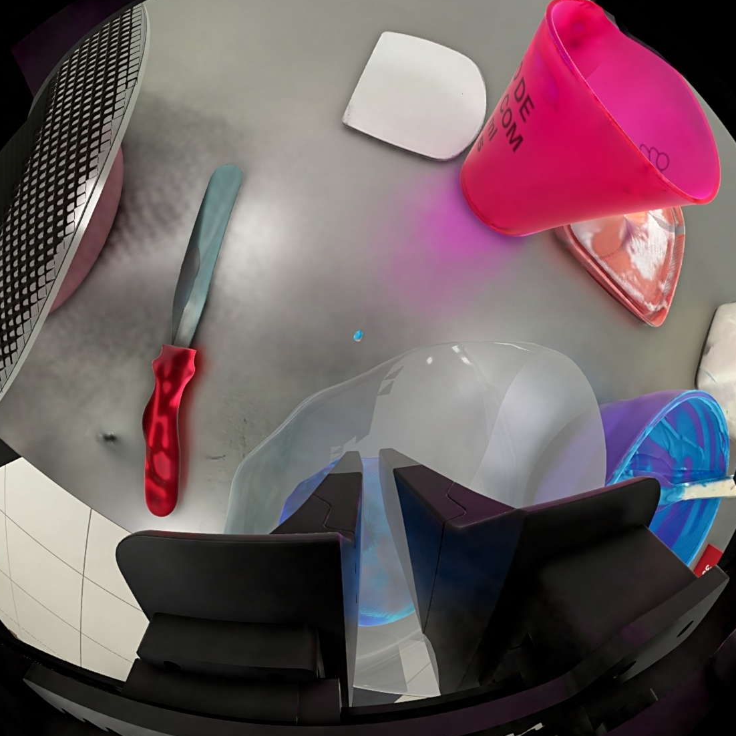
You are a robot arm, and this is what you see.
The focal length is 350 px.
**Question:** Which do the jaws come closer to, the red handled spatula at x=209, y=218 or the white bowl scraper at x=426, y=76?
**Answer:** The red handled spatula

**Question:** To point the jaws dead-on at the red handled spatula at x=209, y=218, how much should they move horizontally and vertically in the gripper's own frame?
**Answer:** 7.9 cm to the left; 9.7 cm up

